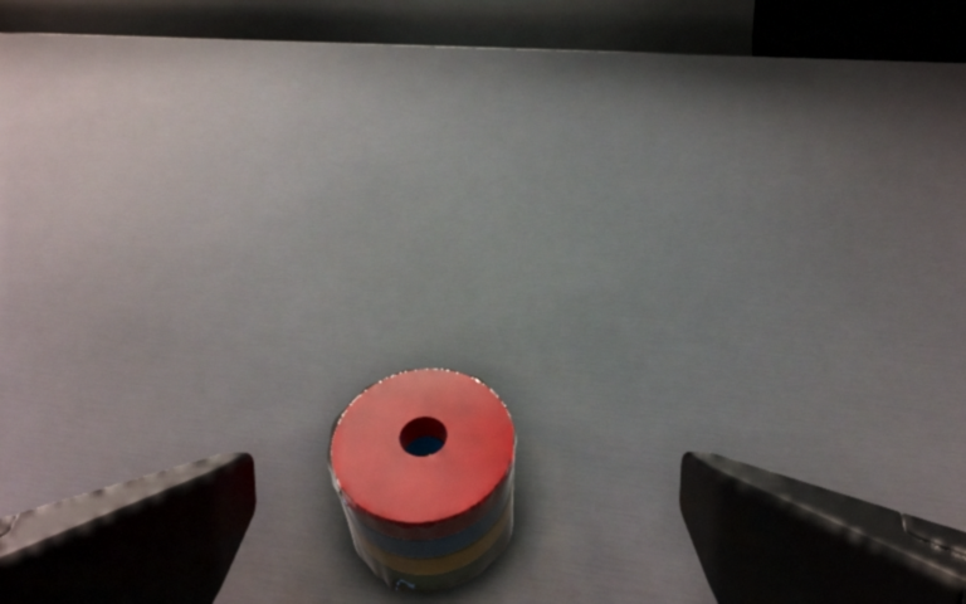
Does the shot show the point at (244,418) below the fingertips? No.
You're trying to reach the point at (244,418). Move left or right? Pretty sure it's left.
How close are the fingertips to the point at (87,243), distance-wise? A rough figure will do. Approximately 9in.
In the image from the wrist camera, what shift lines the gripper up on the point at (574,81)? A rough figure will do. Just 3in right and 5in up.
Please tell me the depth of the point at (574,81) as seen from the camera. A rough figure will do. Roughly 15in.
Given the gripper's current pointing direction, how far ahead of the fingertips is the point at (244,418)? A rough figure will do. Close to 3in.
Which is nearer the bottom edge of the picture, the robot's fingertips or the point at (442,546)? The point at (442,546) is closer to the bottom edge than the robot's fingertips.
